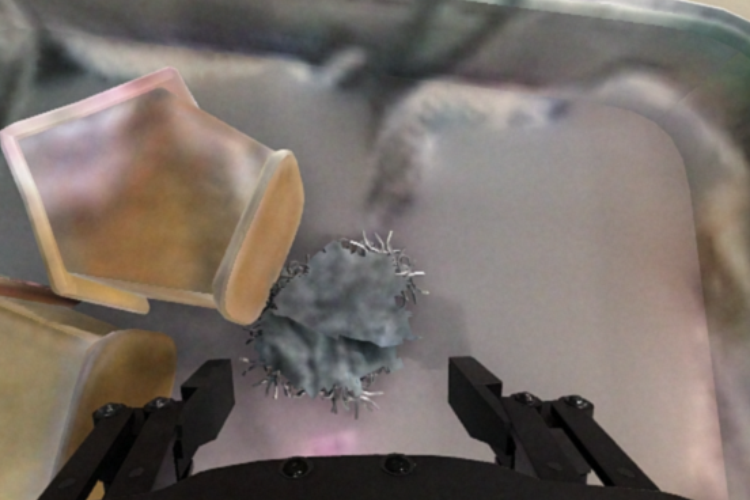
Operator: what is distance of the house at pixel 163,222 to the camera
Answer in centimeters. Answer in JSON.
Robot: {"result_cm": 9.9}
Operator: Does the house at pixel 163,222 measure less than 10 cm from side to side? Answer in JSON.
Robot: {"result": true}
